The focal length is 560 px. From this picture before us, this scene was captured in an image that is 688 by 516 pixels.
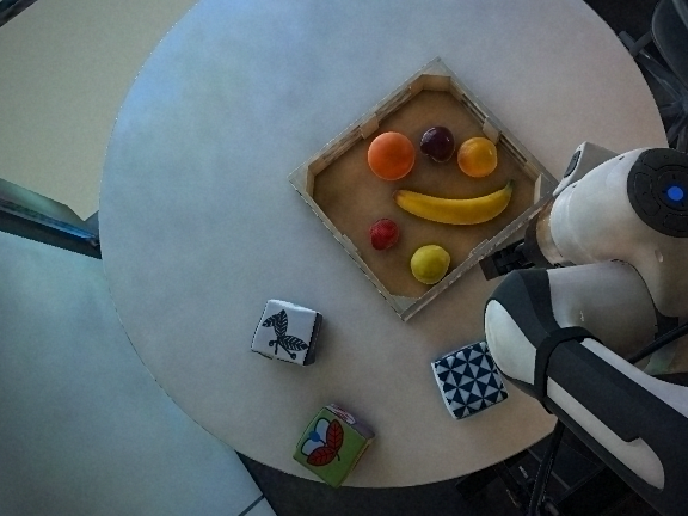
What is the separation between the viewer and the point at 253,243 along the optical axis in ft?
2.97

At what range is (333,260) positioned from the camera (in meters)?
0.88

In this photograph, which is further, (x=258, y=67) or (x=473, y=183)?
(x=258, y=67)

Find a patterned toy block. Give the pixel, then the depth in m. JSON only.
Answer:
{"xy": [460, 384], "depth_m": 0.740}

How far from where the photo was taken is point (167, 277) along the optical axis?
0.92m

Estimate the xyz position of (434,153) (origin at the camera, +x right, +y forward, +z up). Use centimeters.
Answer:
(13.7, 84.2, 15.8)

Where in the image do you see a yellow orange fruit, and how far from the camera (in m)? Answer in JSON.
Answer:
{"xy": [475, 154], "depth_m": 0.810}

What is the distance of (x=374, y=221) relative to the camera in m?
0.88

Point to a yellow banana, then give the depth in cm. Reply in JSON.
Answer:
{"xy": [407, 198], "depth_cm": 84.2}

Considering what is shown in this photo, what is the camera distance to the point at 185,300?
35.64 inches

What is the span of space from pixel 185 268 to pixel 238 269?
0.09 meters

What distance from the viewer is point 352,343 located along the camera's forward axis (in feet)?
2.80

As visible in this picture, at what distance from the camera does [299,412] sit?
2.785ft

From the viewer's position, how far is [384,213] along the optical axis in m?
0.88

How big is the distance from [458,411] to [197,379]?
0.41 metres

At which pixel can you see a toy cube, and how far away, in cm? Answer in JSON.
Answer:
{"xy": [289, 335], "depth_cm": 78.7}

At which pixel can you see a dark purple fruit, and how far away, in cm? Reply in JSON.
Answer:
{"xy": [436, 148], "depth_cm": 83.5}

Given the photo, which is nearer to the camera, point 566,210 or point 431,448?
point 566,210

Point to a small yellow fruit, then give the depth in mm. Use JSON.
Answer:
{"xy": [424, 265], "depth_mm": 808}

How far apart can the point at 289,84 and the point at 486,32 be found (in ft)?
1.10

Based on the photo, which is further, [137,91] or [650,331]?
[137,91]

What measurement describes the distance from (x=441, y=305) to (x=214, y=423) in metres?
0.39

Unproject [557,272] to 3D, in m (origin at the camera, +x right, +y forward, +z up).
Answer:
(0.169, 0.437, -0.012)
